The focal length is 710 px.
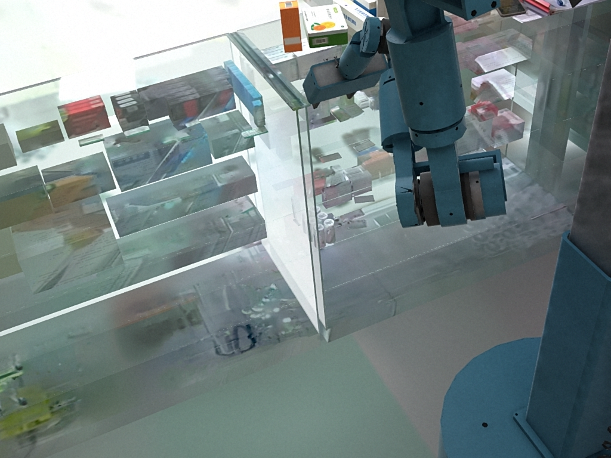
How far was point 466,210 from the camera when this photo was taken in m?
0.987

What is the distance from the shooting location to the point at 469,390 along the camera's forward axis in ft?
5.554

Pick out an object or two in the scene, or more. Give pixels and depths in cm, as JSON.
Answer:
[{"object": "orange medicine box", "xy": [287, 19], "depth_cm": 181.4}]

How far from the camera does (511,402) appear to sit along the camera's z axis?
1658mm

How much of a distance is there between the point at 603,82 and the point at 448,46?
32.8cm

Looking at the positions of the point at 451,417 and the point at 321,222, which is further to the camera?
the point at 321,222

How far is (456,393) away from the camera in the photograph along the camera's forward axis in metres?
1.690

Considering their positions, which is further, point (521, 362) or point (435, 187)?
point (521, 362)

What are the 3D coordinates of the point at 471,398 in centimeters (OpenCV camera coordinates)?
(39.0, 39.8, 167.5)

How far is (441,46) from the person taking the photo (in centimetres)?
85.1

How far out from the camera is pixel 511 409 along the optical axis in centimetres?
164.4

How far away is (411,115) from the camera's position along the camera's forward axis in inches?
36.04

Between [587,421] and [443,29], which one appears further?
[587,421]

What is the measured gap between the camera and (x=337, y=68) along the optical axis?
1279mm

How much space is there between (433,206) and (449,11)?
318 mm

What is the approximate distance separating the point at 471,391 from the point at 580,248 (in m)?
0.588

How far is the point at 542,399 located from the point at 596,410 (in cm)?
12.1

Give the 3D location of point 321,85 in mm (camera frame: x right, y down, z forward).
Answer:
(29, -255, 1269)
